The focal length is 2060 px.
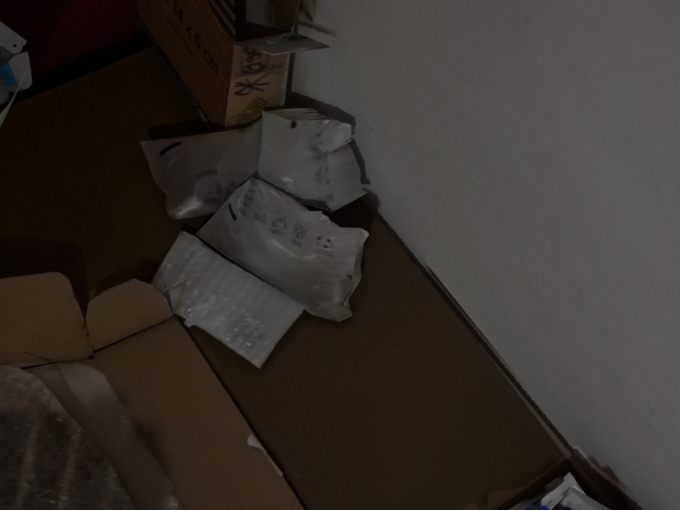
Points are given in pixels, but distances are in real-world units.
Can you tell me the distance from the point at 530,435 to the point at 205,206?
38.3cm

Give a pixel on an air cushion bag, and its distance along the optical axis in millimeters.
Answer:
(280, 255), 1909 millimeters

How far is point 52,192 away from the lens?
200.9cm

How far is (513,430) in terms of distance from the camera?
187.7cm

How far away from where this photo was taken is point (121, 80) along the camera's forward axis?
6.896 feet

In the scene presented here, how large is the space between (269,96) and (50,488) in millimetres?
483

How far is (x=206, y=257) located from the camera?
1.950 metres

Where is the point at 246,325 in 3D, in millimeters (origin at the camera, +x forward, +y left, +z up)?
(1910, 87, -65)

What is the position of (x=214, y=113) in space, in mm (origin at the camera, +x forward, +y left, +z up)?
(2042, 125, 140)

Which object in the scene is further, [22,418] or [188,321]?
[188,321]

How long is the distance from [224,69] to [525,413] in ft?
1.439

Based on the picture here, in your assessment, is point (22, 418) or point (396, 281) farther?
point (396, 281)

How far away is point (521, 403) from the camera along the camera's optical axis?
189.5 cm

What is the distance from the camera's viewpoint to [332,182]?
76.34 inches

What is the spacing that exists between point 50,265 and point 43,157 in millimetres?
134

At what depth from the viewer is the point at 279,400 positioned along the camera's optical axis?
1880mm

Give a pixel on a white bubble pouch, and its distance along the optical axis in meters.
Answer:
(252,331), 1.907 meters

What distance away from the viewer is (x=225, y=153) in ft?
6.509
